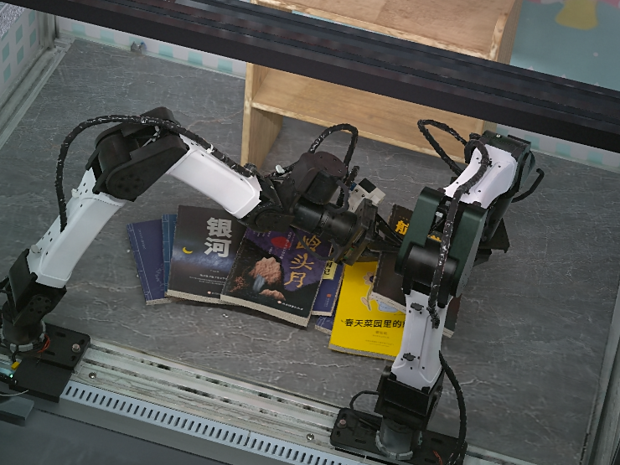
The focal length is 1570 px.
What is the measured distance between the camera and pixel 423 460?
7.668 ft

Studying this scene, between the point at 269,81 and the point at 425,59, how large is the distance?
3.648 feet

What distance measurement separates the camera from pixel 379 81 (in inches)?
62.54

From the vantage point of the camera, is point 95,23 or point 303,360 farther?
point 303,360

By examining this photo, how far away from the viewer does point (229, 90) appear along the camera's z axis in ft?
9.679

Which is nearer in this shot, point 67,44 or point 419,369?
point 419,369

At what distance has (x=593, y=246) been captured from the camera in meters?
2.722

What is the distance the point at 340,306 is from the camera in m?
2.538

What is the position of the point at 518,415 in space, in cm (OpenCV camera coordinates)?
(32.4, 28.5, 243.7)

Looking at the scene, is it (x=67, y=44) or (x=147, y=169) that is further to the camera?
(x=67, y=44)

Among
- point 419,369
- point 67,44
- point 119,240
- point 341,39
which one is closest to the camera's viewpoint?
point 341,39

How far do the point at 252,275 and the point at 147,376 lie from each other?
0.804ft

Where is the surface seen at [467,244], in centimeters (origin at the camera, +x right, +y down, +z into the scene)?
(20.8, 1.5, 206.6)

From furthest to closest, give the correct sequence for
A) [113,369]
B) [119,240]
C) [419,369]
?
[119,240] > [113,369] > [419,369]

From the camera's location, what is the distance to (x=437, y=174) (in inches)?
111.14

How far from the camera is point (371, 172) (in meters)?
2.814

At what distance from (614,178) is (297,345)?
2.405 ft

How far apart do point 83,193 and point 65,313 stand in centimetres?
30.7

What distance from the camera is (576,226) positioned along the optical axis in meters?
2.755

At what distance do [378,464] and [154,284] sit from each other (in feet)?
1.611

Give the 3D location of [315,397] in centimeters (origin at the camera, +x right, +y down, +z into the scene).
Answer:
(0.8, 25.6, 242.8)

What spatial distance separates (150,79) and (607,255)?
2.999 ft

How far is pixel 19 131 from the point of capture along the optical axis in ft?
9.257
